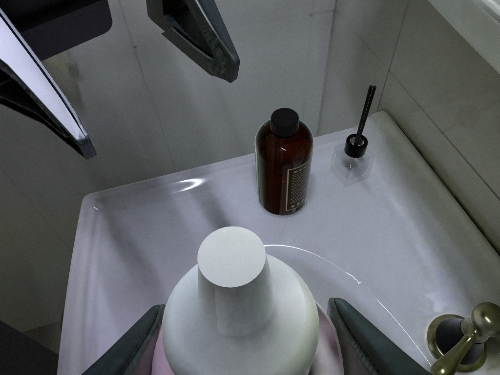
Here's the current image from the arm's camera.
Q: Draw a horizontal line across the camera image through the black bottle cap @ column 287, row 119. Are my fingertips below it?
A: Yes.
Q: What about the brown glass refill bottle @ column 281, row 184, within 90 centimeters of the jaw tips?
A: Yes.
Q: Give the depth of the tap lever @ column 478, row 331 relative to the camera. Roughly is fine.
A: Approximately 36 centimeters.
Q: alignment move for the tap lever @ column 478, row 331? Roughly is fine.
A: Right: 22 centimeters / down: 20 centimeters.
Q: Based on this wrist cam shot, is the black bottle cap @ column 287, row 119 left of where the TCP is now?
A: No.
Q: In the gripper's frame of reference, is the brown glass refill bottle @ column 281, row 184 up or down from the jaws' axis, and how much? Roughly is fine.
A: Down: 12 centimeters.
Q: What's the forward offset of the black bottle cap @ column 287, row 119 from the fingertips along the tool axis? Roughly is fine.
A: Approximately 34 centimeters.
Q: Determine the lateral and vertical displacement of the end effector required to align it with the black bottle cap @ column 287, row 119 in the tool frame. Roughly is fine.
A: Right: 5 centimeters / down: 4 centimeters.
